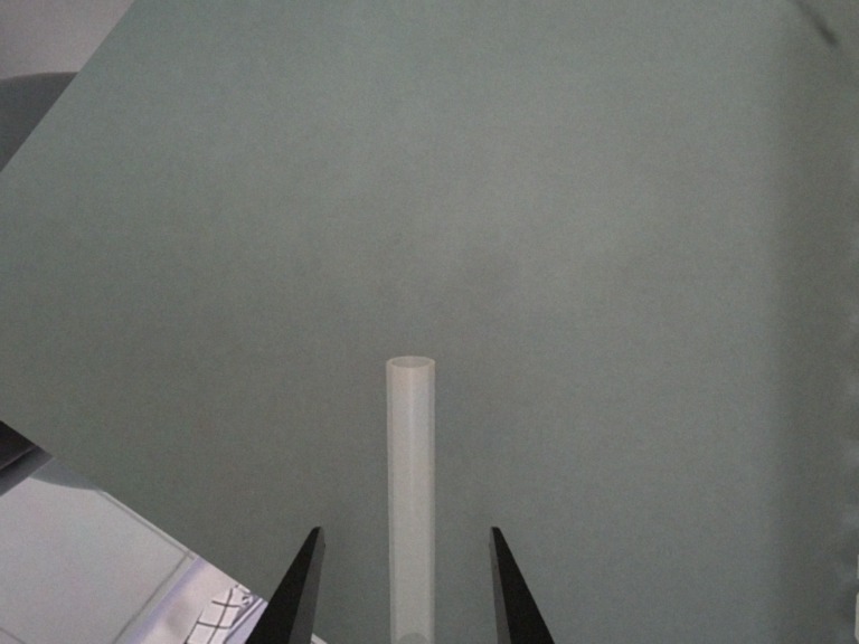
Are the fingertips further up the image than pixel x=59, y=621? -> Yes.
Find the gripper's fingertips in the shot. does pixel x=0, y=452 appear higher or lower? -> Pixel x=0, y=452 is higher in the shot.
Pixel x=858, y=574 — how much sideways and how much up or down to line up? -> Correction is 131 millimeters right and 42 millimeters down.
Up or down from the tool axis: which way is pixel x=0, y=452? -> The gripper should go down.
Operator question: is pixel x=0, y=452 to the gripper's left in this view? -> Yes.
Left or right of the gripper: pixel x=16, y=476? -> I'd say left.
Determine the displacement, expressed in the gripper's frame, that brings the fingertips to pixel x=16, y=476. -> Go 309 millimeters left, 181 millimeters down and 193 millimeters forward.
